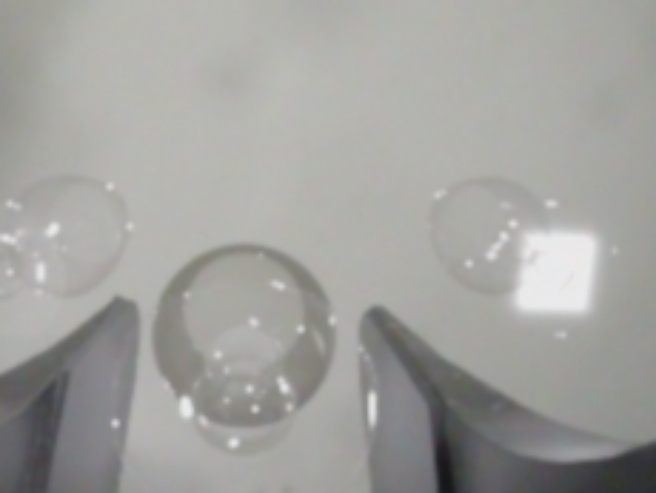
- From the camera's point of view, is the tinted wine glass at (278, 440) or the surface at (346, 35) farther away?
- the surface at (346, 35)
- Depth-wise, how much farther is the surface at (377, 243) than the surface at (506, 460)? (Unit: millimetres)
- 266mm
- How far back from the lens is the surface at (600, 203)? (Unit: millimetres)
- 340mm
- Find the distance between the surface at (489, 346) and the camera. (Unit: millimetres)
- 350mm
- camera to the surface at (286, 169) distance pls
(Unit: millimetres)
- 322mm
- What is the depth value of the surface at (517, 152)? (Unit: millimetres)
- 331mm
